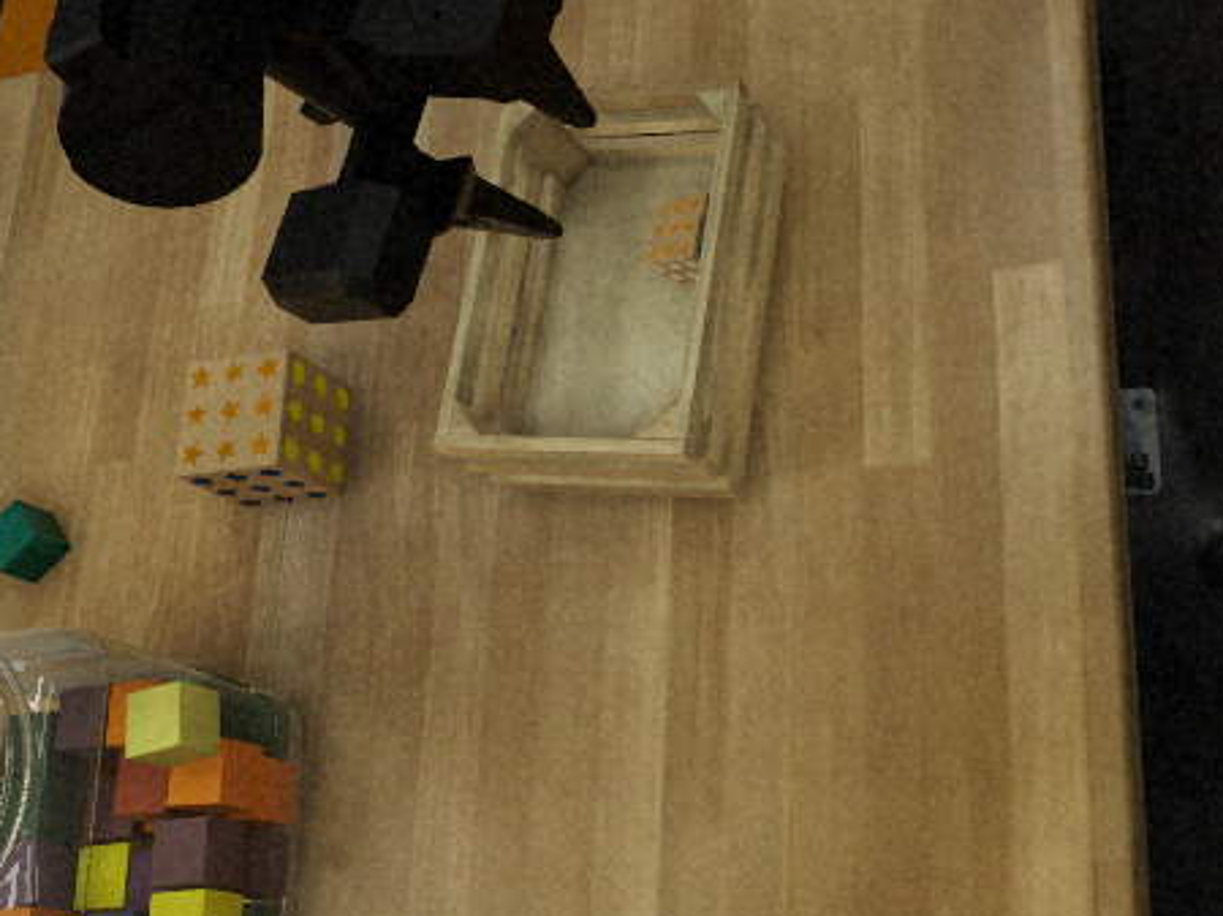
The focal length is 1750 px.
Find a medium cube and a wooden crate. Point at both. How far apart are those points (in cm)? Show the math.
Medium cube: pixel (243, 411), depth ≈ 75.1 cm
Wooden crate: pixel (656, 354), depth ≈ 74.0 cm
Offset across the image ≈ 17.9 cm
Depth offset = 75.1 - 74.0 = 1.1 cm
Total distance = √(offset across the image² + depth offset²) = √(17.9² + 1.1²) = 17.9 cm
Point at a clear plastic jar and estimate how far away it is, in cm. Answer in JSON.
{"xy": [161, 808], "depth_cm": 64.5}
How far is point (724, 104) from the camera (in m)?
0.704
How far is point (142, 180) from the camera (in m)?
0.512
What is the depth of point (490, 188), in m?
0.634
